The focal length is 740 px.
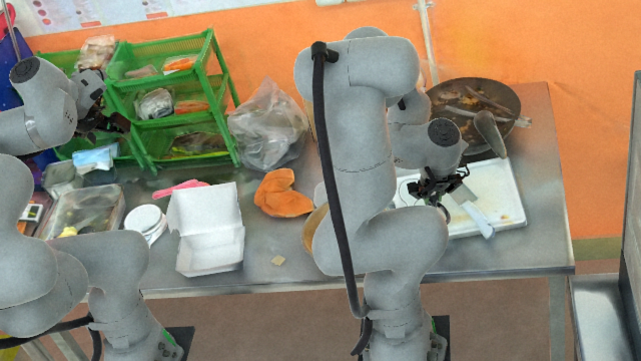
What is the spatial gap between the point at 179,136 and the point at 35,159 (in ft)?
1.45

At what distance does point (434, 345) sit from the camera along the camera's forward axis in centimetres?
156.1

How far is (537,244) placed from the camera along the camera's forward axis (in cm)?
177.4

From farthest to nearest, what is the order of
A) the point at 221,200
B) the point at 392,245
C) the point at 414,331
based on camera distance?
the point at 221,200 → the point at 414,331 → the point at 392,245

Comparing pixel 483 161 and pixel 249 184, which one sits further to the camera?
pixel 249 184

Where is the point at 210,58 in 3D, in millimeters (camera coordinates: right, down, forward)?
(-308, -342, 2090)

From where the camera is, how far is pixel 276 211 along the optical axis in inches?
79.82

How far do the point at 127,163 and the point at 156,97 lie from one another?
0.27 meters

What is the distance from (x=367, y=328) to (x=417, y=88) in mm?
529

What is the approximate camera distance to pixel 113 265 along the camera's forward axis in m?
1.48

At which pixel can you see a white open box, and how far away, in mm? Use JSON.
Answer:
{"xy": [221, 224], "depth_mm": 1983}

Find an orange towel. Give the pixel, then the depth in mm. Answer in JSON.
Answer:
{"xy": [277, 184], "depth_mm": 2062}

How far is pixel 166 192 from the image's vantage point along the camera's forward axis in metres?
2.14

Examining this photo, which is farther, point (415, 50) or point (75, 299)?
point (75, 299)

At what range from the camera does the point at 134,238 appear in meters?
1.50

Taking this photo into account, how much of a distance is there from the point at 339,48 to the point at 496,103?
91.0 centimetres

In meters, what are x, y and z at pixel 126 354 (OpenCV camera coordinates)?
(-0.426, 0.382, 1.635)

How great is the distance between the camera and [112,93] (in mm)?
2082

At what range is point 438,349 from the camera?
158.5 cm
